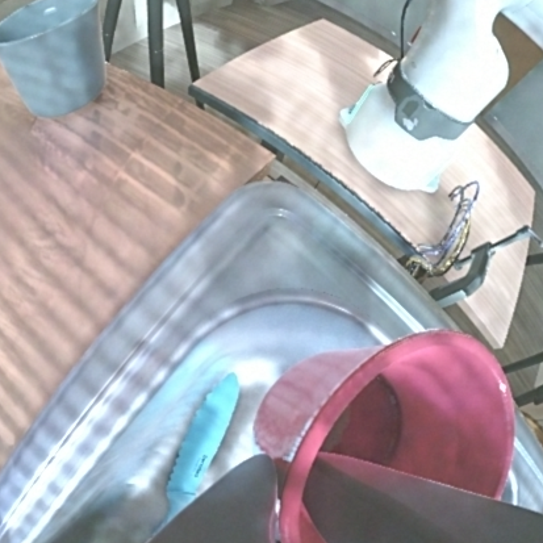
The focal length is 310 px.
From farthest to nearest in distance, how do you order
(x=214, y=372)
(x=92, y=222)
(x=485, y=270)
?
(x=485, y=270) → (x=214, y=372) → (x=92, y=222)

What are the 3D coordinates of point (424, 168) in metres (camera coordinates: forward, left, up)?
(0.385, -0.212, 0.146)

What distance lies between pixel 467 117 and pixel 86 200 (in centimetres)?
39.7

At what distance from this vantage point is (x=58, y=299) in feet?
0.516

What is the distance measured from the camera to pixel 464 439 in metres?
0.097

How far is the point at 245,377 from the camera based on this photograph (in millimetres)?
333

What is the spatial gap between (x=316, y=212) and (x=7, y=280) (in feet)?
0.683

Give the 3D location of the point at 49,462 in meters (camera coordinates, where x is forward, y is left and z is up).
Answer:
(0.117, 0.123, -0.103)

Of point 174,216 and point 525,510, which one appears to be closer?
point 525,510

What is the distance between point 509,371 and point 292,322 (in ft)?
2.797

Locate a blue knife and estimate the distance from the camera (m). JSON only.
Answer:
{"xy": [213, 414], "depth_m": 0.307}

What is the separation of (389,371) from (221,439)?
9.68 inches

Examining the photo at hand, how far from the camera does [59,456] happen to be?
122 mm

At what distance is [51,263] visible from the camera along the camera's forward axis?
0.163 m

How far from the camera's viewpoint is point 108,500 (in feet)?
0.804

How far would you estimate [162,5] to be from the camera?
345mm

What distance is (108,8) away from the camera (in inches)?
14.14

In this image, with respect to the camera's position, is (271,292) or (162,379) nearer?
(162,379)
